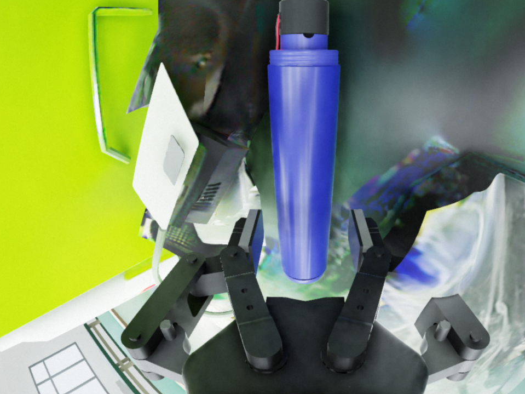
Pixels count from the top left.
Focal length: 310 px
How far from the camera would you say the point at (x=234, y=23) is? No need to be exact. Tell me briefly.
Maybe 16 centimeters.

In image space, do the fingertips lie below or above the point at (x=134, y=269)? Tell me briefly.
In the camera image, the fingertips are above the point at (x=134, y=269).

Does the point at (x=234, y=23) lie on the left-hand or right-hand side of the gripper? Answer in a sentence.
That's left.

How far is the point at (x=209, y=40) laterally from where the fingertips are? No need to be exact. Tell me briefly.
5 centimeters left.

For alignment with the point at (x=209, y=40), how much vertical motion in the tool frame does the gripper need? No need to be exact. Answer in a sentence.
Move 10 centimeters up.

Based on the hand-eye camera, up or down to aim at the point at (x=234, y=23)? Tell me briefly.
Up from the camera's view.

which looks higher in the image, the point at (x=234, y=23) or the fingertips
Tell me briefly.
The point at (x=234, y=23) is higher in the image.

